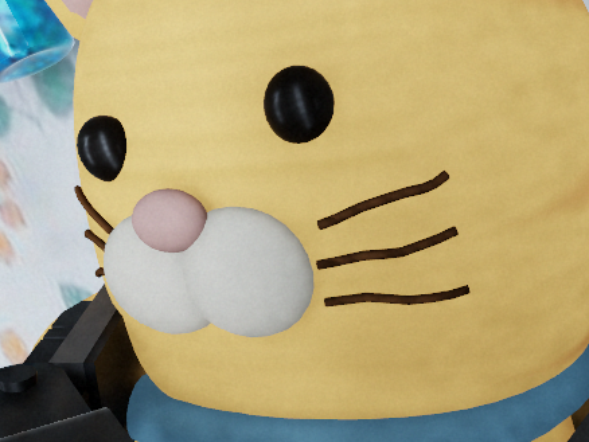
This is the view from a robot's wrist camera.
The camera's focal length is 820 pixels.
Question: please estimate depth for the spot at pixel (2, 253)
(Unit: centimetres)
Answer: 44.5

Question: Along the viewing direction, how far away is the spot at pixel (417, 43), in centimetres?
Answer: 9.9

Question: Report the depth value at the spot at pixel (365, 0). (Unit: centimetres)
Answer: 10.0

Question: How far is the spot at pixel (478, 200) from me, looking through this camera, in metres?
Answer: 0.100

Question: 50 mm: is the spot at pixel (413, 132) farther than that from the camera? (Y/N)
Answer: Y.

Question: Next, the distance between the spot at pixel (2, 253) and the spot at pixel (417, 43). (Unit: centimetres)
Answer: 38.6

